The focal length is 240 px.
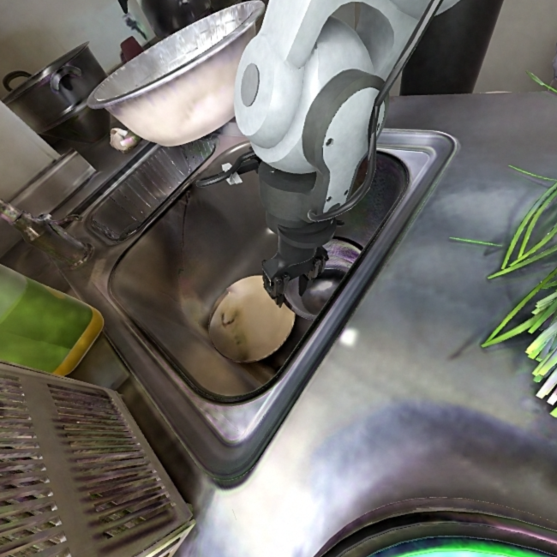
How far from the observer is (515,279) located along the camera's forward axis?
18.6 cm

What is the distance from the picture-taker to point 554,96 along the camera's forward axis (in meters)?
0.27

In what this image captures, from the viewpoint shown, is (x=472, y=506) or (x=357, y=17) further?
(x=357, y=17)

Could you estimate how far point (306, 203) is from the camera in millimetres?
209

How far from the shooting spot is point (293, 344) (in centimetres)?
43.6

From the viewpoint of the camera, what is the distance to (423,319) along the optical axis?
0.615 ft

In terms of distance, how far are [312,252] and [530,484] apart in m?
0.23

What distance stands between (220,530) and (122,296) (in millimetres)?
306

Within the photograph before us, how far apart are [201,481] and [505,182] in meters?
0.36

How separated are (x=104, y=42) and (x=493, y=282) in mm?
1411

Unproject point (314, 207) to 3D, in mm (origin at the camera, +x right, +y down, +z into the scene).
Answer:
(29, -57, 201)

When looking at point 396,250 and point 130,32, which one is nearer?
point 396,250

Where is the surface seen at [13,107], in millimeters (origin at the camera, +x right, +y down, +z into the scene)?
(-627, -399, 526)

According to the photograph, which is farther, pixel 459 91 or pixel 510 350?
pixel 459 91

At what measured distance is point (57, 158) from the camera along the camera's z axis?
505 mm

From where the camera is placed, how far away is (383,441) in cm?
15.4

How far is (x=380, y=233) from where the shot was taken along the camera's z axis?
25.2cm
